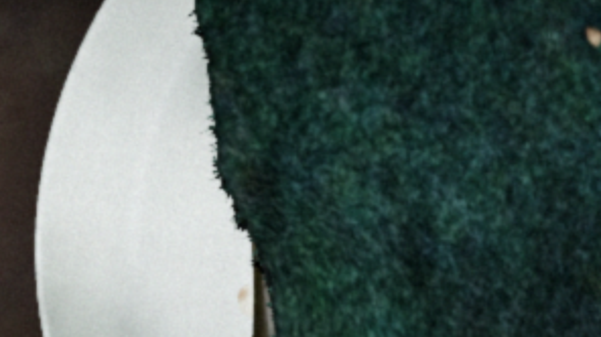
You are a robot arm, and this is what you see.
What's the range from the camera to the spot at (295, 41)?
Approx. 8.0 centimetres
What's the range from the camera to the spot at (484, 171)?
Approx. 7.7 centimetres
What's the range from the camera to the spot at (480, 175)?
Approx. 7.7 centimetres
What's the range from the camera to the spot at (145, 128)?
Approx. 19.8 centimetres
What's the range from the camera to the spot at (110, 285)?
Approx. 18.2 centimetres
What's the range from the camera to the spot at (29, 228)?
Approx. 20.3 centimetres
